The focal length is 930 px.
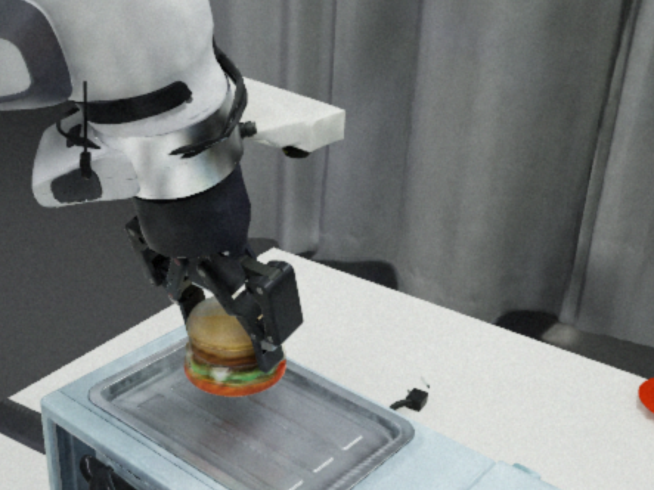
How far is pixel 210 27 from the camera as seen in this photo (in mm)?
528

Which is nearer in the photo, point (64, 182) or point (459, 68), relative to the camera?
point (64, 182)

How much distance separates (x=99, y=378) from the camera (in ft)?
2.489

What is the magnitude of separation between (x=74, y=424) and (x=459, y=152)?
1.972 meters

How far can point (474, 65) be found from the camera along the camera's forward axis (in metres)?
2.444

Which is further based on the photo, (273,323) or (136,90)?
(273,323)

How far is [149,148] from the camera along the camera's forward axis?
536mm

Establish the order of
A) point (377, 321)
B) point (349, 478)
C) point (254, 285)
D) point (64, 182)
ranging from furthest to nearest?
point (377, 321) → point (349, 478) → point (254, 285) → point (64, 182)

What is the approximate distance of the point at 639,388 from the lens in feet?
3.682

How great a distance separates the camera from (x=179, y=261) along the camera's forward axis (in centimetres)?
64.2

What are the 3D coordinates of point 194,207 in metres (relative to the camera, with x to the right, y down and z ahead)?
(-0.082, -0.023, 0.576)

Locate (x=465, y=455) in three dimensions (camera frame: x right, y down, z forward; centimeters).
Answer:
(10.4, 15.7, 69.1)

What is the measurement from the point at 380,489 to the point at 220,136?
0.915ft

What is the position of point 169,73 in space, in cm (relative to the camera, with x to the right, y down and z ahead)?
(-8.7, -9.4, 51.4)

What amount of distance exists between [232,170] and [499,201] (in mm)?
2108

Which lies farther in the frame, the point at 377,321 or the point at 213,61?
the point at 377,321

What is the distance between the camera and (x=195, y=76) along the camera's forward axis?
52.9 cm

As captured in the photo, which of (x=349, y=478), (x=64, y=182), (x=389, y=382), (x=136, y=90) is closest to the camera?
(x=136, y=90)

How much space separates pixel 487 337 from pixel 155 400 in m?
0.605

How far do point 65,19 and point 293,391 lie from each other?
1.246 ft

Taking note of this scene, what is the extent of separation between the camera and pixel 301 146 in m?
0.608

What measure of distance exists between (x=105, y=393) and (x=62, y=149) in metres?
0.247

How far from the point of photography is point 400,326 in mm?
1252
